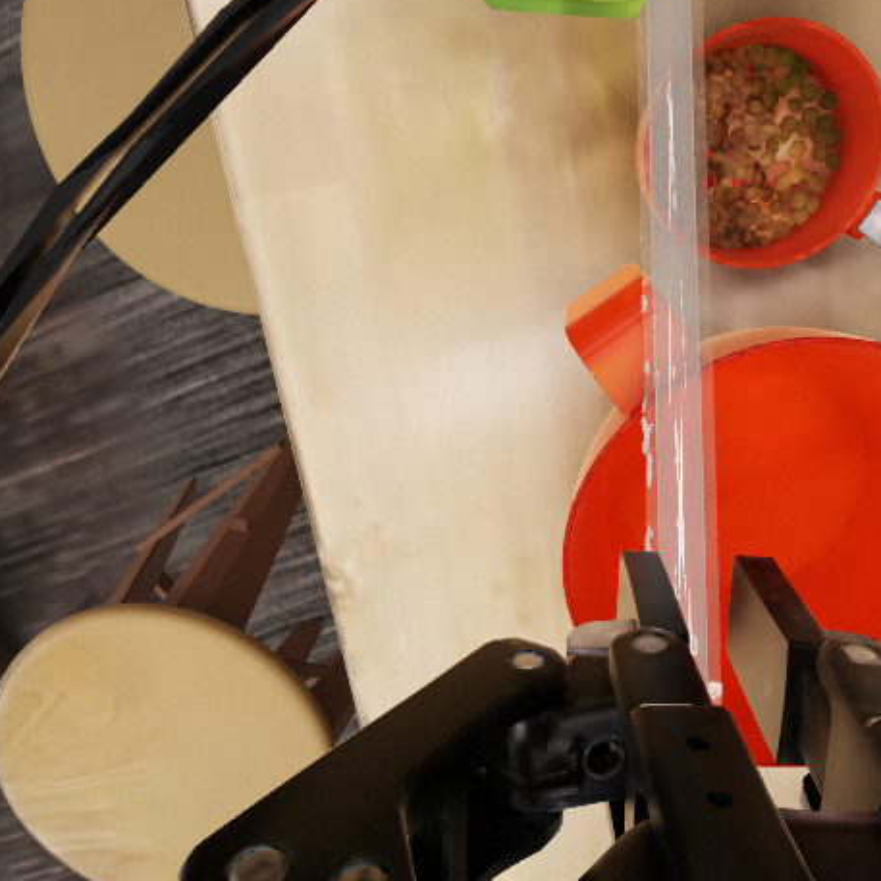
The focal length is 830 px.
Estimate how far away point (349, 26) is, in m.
0.283
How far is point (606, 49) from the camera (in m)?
0.280
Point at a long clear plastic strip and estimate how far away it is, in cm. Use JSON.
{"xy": [666, 33], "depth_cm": 22.3}
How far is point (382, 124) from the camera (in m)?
0.292
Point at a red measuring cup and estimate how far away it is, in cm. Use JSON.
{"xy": [860, 155], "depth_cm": 26.4}
